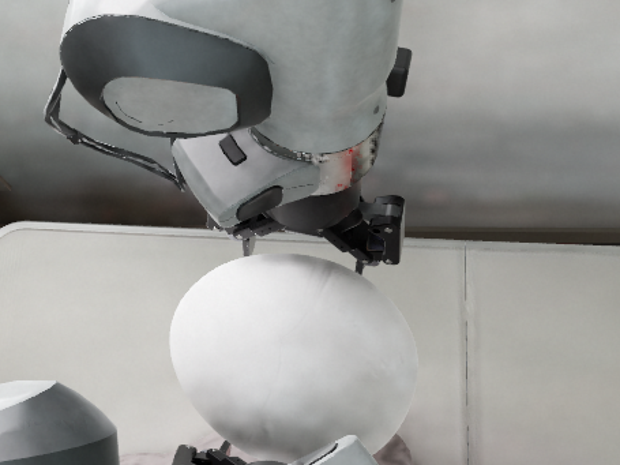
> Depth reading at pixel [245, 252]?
653 mm, roughly.
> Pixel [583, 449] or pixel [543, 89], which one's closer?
It's pixel [583, 449].
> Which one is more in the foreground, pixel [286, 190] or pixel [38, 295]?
Pixel [286, 190], I think.
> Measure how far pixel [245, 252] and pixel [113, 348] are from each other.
Approximately 365 mm.
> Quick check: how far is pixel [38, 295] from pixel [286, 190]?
Looks like 583 mm.
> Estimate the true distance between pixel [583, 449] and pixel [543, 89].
Best guess: 468 mm.
